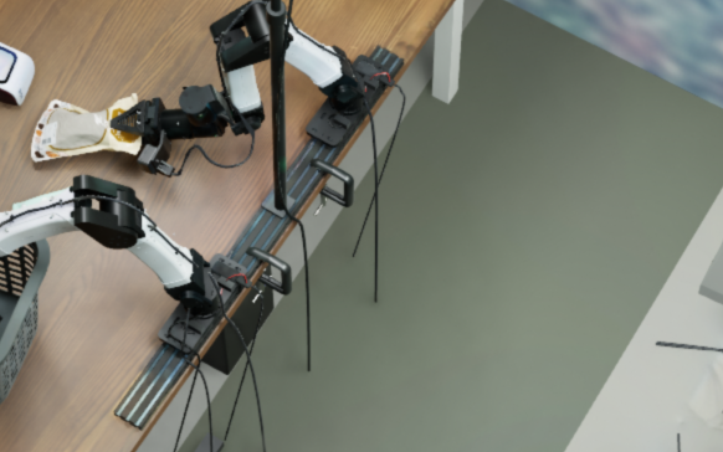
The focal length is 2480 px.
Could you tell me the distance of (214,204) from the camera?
4653 millimetres

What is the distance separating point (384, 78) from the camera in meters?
4.715

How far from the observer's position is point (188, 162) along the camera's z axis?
469.5cm

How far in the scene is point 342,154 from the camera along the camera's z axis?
15.442 feet

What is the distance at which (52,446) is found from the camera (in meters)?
4.428

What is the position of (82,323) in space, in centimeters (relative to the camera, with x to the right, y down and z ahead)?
(-50.8, 17.8, 454.0)

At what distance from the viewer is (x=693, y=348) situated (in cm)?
531.7

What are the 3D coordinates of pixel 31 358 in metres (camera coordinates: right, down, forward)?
(-0.596, 0.239, 4.508)

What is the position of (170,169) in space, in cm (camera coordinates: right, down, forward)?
(-35.1, -10.4, 458.9)

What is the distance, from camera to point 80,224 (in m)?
4.115

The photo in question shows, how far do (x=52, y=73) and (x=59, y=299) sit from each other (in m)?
0.483

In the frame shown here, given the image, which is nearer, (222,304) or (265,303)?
(222,304)

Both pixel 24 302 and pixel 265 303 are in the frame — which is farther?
pixel 265 303

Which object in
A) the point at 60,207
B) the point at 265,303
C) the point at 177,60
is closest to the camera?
the point at 60,207

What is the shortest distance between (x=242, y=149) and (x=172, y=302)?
1.126ft

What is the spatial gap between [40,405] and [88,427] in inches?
3.89

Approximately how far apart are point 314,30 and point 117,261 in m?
0.618

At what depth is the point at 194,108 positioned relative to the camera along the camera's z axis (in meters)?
4.512

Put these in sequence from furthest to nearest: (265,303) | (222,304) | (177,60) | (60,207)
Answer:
1. (265,303)
2. (177,60)
3. (222,304)
4. (60,207)

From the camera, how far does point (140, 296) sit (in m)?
4.565

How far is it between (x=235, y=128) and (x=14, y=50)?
478 mm

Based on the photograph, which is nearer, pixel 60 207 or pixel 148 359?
pixel 60 207

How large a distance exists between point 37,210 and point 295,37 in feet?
1.912
